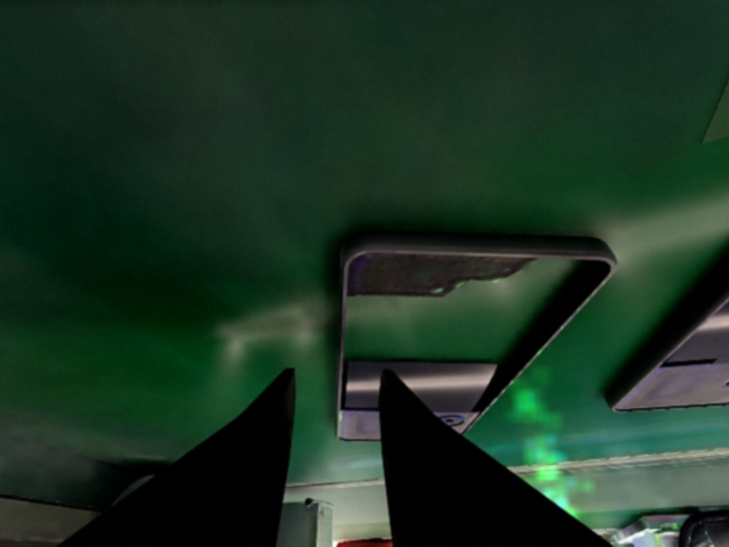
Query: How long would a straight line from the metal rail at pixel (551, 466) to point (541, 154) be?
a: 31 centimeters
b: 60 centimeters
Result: a
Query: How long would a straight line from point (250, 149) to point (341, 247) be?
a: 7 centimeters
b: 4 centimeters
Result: b
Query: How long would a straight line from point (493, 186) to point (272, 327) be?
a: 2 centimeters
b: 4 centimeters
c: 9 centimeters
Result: c
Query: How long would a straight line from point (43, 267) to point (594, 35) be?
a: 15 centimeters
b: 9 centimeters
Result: a
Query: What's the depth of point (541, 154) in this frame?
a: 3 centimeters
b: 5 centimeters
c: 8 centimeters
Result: c
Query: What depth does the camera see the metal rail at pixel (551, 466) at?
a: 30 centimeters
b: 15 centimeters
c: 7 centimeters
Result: a
